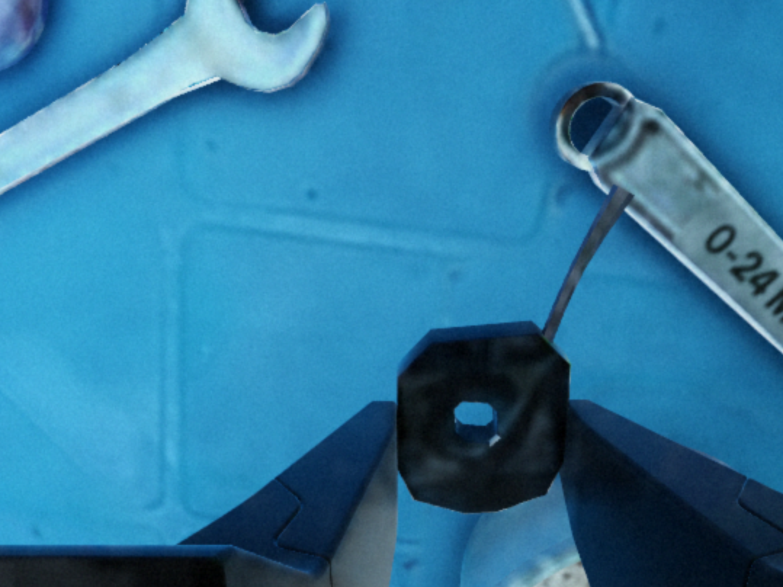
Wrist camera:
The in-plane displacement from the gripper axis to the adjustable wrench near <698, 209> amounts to 5.6 cm to the right and 2.4 cm up.
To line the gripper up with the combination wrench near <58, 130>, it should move 9.0 cm to the left and 4.1 cm up.
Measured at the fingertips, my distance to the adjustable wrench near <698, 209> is 8.7 cm.
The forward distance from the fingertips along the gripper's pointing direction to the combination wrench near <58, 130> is 6.6 cm.
